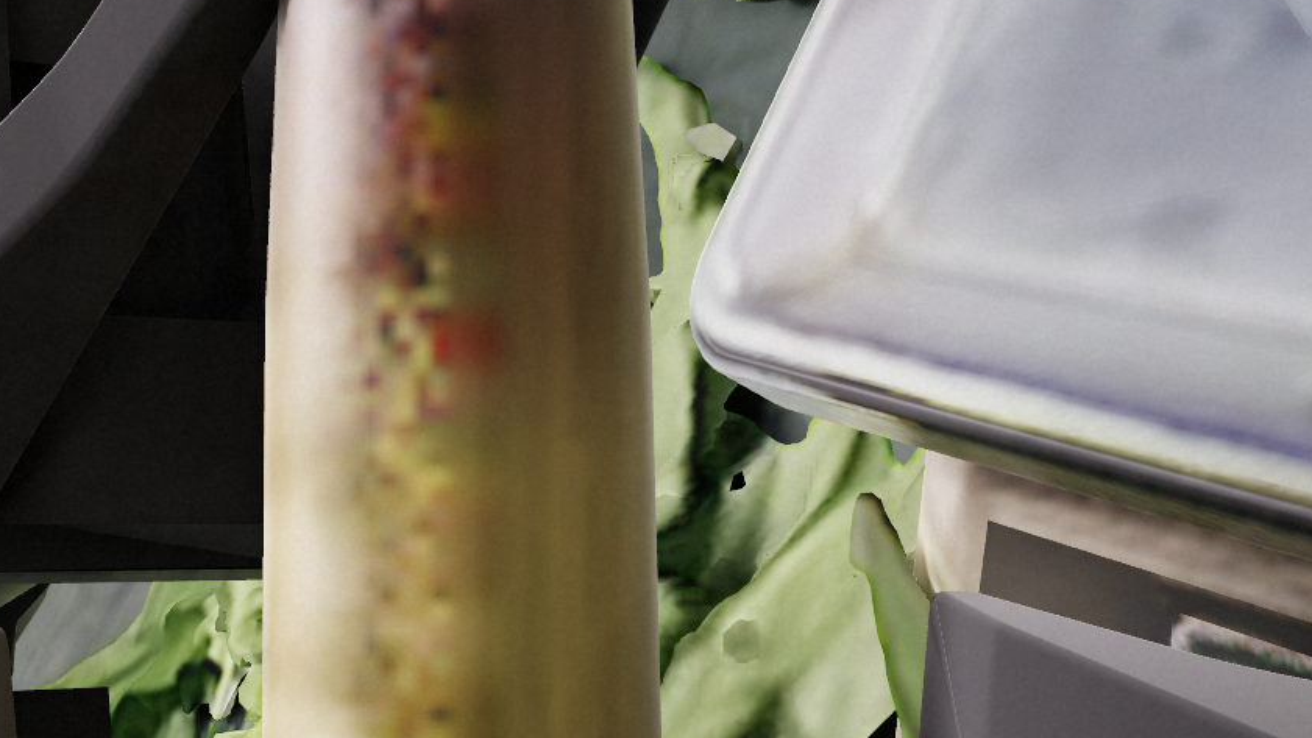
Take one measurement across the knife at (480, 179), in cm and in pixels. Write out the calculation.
True size: about 2.4 cm
Opposite edges: (271, 179), (642, 179)
Apparent size = 642 - 271 = 371 px
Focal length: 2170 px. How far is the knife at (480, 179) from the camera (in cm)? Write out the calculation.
Depth = focal length * true size / apparent size = 2170 * 2.4 / 371 = 14.0 cm
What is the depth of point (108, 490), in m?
0.198
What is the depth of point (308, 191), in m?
0.140
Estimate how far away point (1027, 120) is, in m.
0.295
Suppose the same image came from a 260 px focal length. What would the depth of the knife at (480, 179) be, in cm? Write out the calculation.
Depth = focal length * true size / apparent size = 260 * 2.4 / 371 = 1.7 cm
